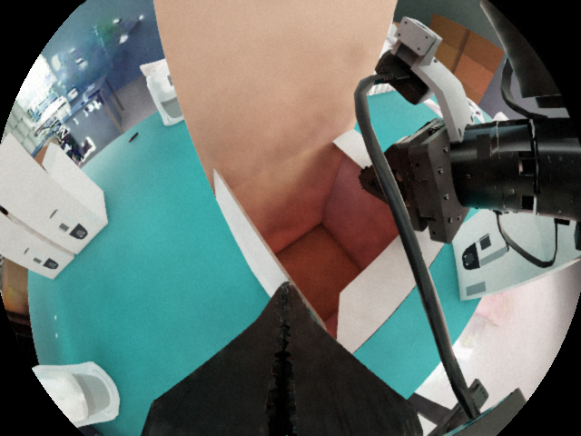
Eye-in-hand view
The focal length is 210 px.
The spot at pixel [355, 289] has a depth from the camera of 5 inches.
In camera coordinates, the spot at pixel [267, 60] has a depth of 3 inches.
When the spot at pixel [297, 64] and the spot at pixel [169, 264] are compared by camera distance, the farther is the spot at pixel [169, 264].
Ranking the spot at pixel [113, 252] and the spot at pixel [231, 165] by depth, the farther comes out as the spot at pixel [113, 252].
The spot at pixel [387, 312] lies at roughly 5 inches from the camera.
The actual distance between the spot at pixel [297, 64] and the spot at pixel [113, 252] is close to 22 inches.
